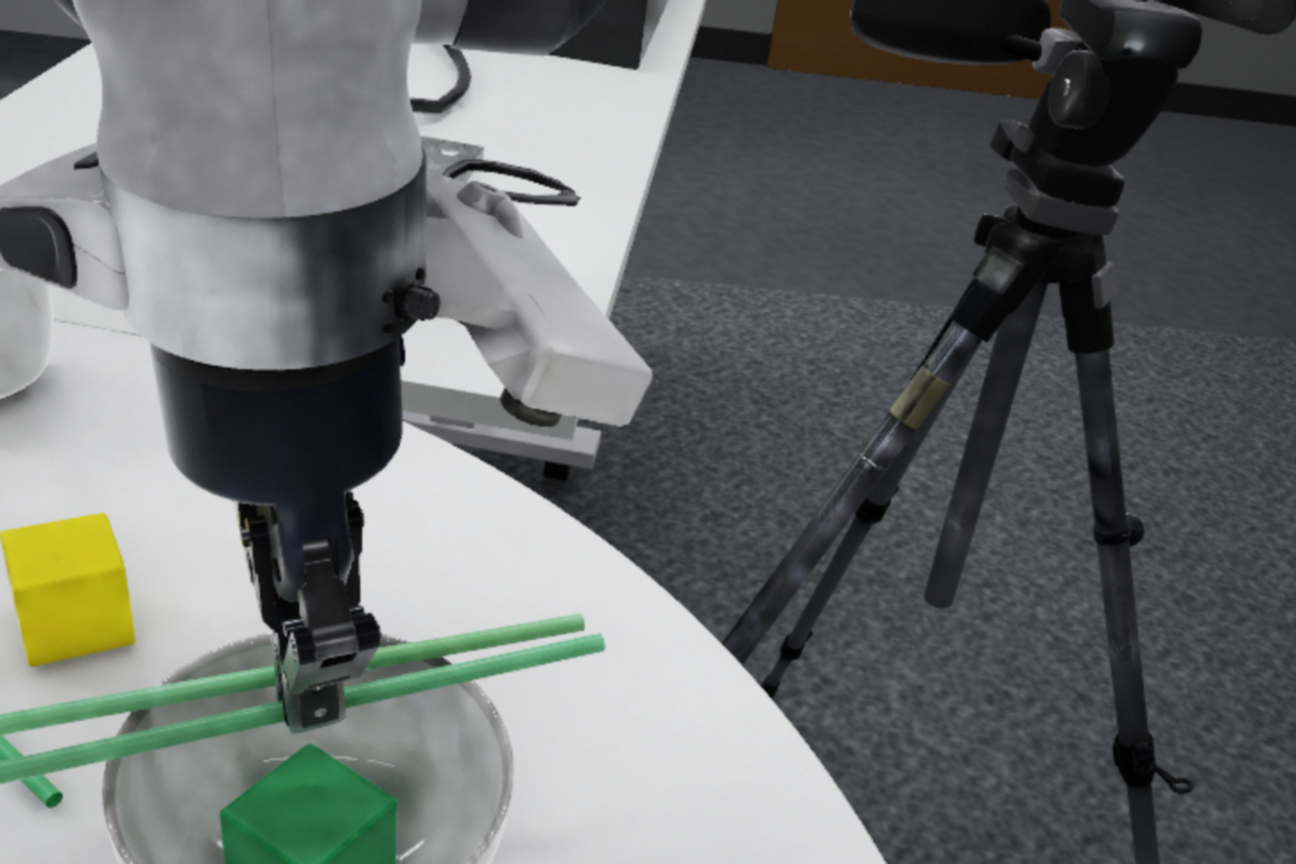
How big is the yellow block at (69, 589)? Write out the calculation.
Real size ≈ 6.7 cm
Endpoints: (55, 521), (84, 655)
Apparent size = √((84 - 55)² + (655 - 521)²) = 137 px
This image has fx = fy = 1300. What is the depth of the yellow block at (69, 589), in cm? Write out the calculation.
Distance = focal length · real size / apparent size = 1300 · 6.7 / 137 = 63.6 cm
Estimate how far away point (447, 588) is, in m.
0.716
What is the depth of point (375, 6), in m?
0.321
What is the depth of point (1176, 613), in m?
2.001
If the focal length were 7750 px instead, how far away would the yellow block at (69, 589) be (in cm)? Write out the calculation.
Distance = focal length · real size / apparent size = 7750 · 6.7 / 137 = 379.0 cm
